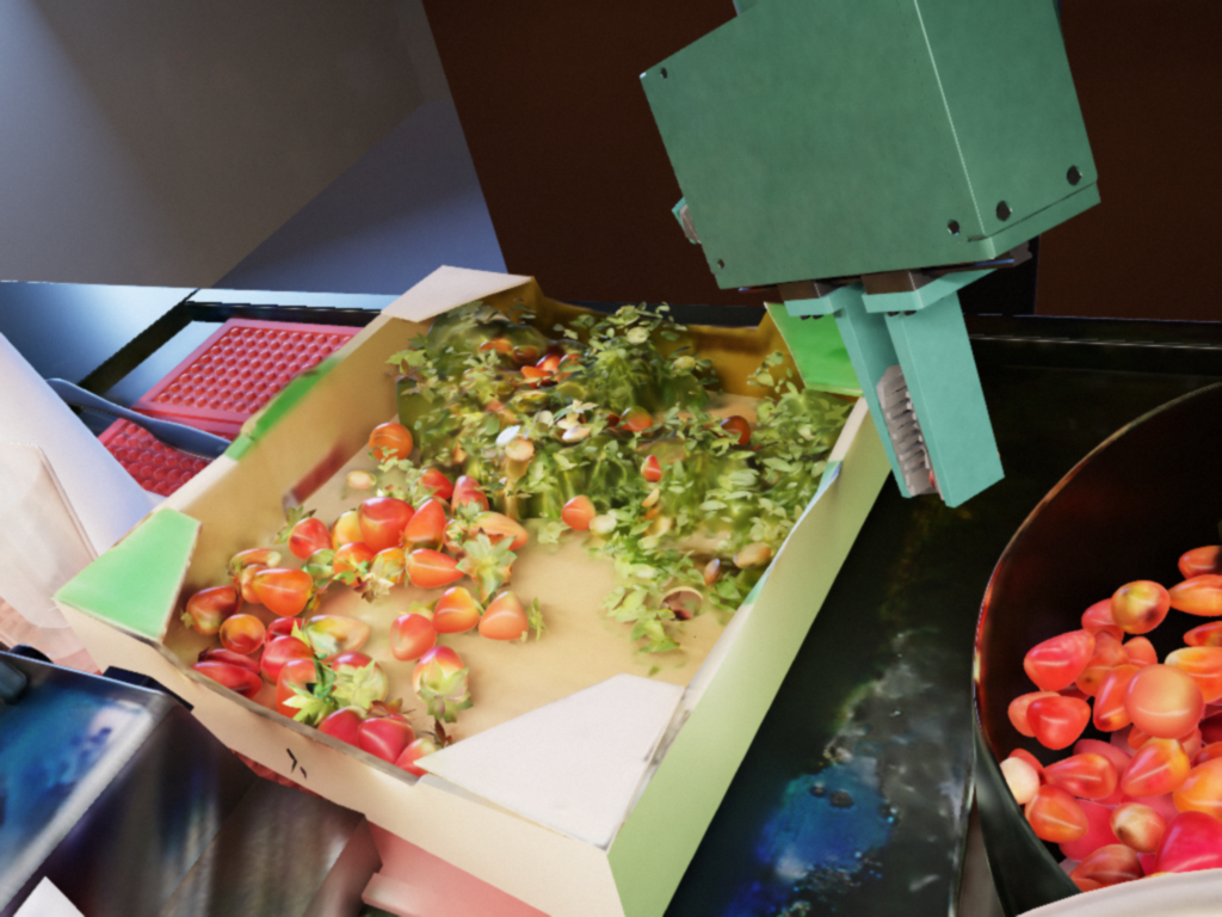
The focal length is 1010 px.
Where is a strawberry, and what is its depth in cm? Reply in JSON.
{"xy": [301, 541], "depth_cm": 56.1}
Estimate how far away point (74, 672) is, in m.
0.328
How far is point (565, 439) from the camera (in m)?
0.555
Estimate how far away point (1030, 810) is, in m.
0.392
